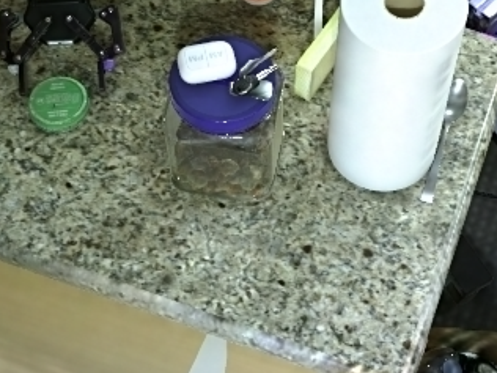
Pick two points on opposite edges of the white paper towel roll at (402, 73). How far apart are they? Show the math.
Actual size ≈ 12.8 cm
Edge pixels: (335, 58), (451, 85)
Size in the image = √((451 − 335)² + (85 − 58)²) = 119 px
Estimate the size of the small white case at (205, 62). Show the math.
Actual size ≈ 6.0 cm
Edge pixels: (177, 67), (234, 57)
Size in the image = √((234 − 177)² + (67 − 57)²) = 58 px
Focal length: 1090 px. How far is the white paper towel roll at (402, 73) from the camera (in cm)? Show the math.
Depth = focal length × actual size / size in the image = 1090 × 12.8 / 119 = 117.2 cm
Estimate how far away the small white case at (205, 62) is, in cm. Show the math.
Depth = focal length × actual size / size in the image = 1090 × 6.0 / 58 = 112.8 cm
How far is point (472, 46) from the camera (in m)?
1.43
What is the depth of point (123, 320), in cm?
127.5
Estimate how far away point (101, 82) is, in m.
1.31
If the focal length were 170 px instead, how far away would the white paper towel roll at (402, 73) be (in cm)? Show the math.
Depth = focal length × actual size / size in the image = 170 × 12.8 / 119 = 18.3 cm
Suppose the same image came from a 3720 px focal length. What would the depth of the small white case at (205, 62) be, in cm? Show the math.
Depth = focal length × actual size / size in the image = 3720 × 6.0 / 58 = 384.8 cm
